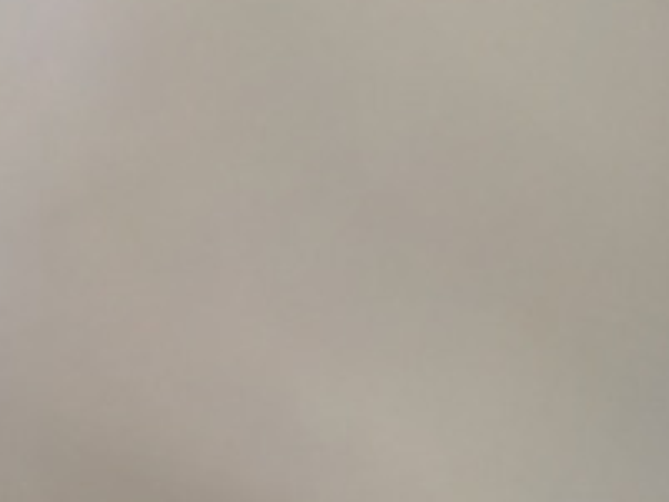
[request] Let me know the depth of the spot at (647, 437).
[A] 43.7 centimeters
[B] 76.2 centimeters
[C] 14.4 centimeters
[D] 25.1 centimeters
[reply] C
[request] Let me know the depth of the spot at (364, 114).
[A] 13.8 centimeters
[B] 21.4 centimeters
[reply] A
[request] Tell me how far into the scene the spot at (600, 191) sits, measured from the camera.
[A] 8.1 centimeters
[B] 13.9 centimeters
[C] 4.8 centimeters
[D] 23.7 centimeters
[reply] B
